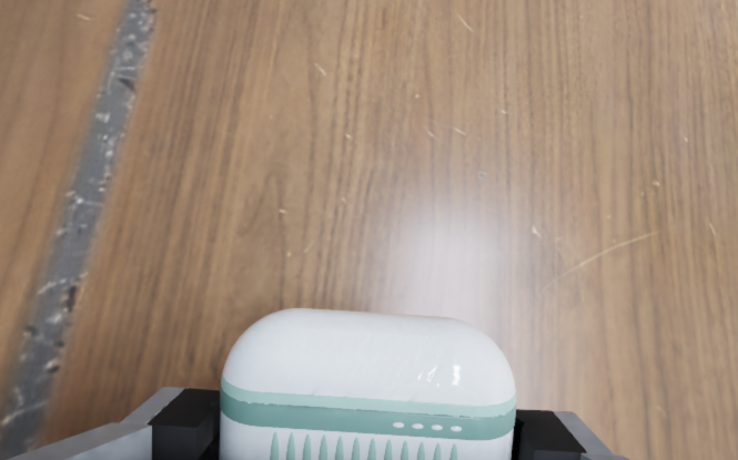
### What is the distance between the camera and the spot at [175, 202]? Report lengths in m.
0.191 m

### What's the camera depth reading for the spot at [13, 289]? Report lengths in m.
0.179 m

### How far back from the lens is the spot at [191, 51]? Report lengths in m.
0.211 m

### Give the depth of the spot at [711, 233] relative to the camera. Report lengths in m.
0.196 m

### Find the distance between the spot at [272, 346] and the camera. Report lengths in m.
0.071 m

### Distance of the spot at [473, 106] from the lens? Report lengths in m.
0.209 m

